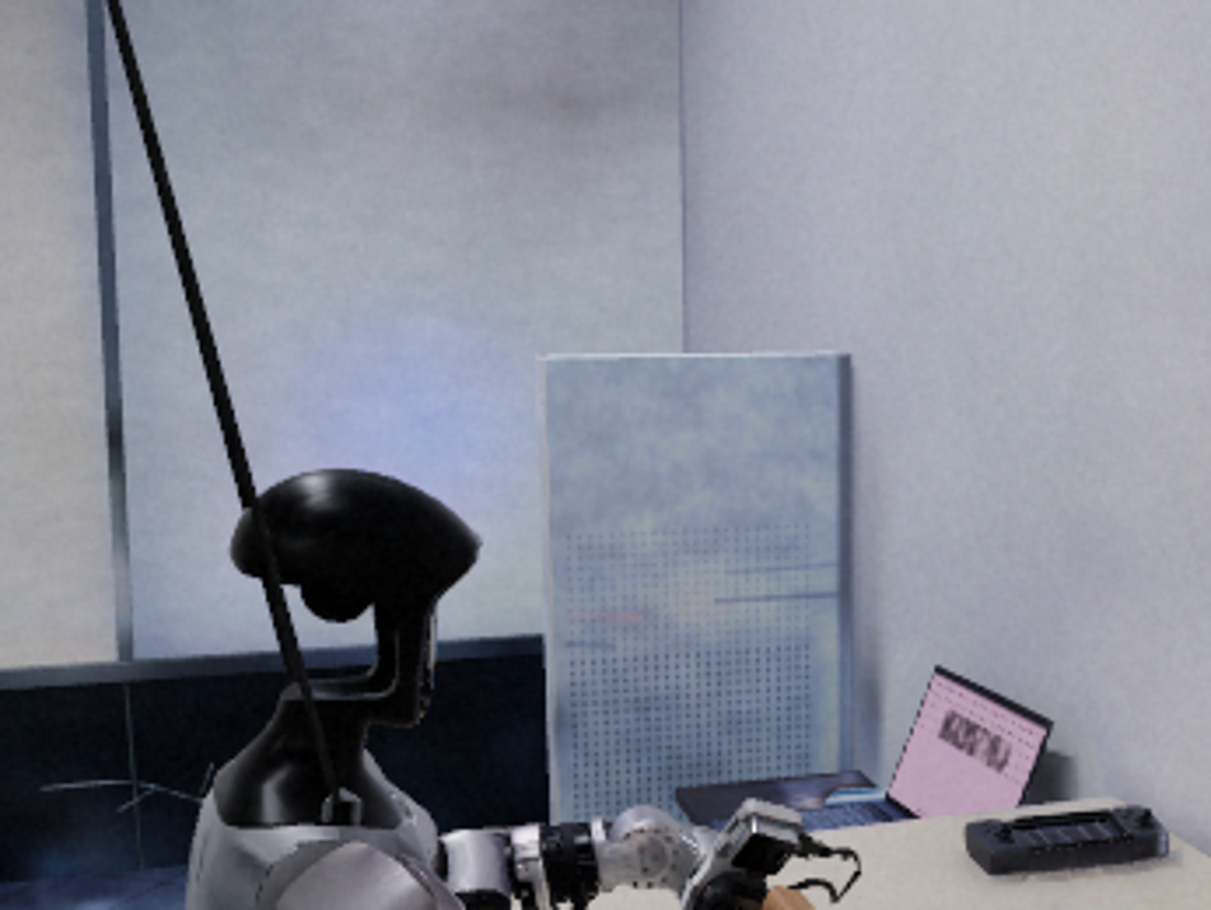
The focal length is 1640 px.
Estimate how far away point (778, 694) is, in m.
2.974
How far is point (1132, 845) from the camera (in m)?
1.789
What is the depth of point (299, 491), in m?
0.932
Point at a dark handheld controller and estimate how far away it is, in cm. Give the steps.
Location: (1002, 838)
Endpoints: (966, 851), (1168, 830)
Span in the image = √((1168 − 966)² + (851 − 830)²) = 203 px
Real span ≈ 22.6 cm
Distance from the camera = focal length × real span ÷ span in the image = 1640 × 22.6 ÷ 203 = 182.6 cm
